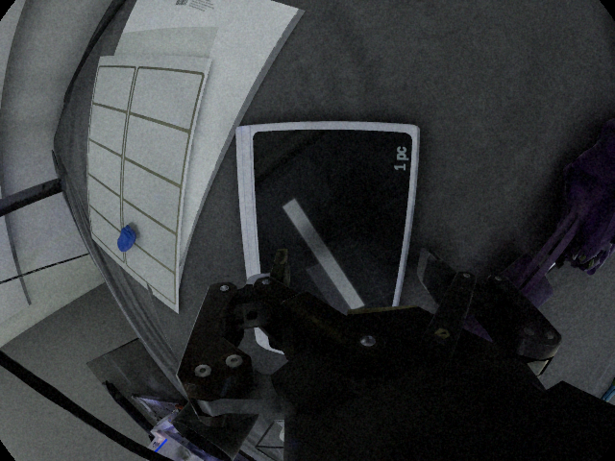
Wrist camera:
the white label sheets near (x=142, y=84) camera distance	7.4 inches
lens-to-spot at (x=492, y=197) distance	5.3 inches
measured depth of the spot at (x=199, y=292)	10.0 inches
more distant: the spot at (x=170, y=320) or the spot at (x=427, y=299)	the spot at (x=170, y=320)
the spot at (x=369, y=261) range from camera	6.3 inches
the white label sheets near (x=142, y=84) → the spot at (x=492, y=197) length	12.3 inches
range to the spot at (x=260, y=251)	7.3 inches
